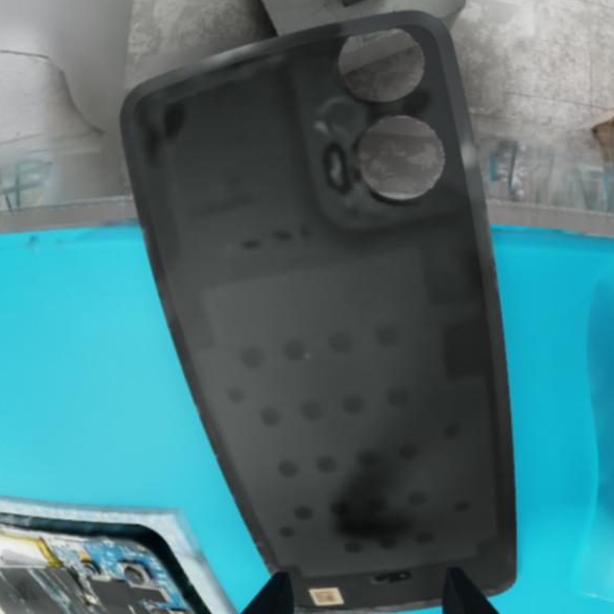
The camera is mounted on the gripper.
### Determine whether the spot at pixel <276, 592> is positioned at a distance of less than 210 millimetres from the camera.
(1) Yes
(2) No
1

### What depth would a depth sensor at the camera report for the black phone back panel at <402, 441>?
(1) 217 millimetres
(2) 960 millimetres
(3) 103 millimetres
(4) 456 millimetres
3

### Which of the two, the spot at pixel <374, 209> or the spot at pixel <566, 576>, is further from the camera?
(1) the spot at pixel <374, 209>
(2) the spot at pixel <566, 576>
2

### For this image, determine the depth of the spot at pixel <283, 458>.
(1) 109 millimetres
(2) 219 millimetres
1

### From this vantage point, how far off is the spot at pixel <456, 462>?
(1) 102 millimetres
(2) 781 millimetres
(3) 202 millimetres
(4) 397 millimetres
1

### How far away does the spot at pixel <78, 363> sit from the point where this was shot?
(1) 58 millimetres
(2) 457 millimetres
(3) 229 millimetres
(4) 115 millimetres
4

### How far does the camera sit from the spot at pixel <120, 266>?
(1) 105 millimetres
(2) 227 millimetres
1

